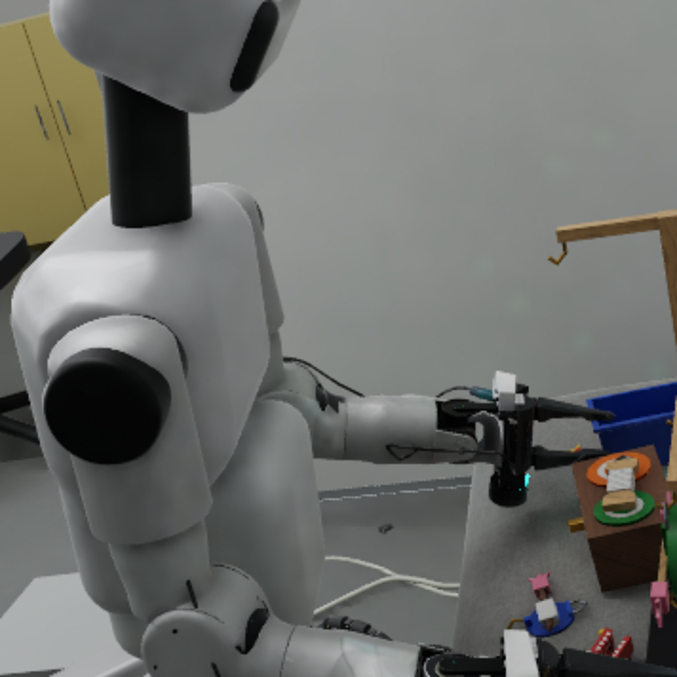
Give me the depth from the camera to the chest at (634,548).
1.01 m
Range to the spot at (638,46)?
1.57 m
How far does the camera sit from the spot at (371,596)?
1.78 m
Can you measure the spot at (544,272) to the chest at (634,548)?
0.77 m
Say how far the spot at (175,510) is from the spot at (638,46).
1.09 m
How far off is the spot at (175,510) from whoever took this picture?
0.76 m
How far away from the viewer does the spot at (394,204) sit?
1.73 m
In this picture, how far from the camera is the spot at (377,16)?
1.63 m
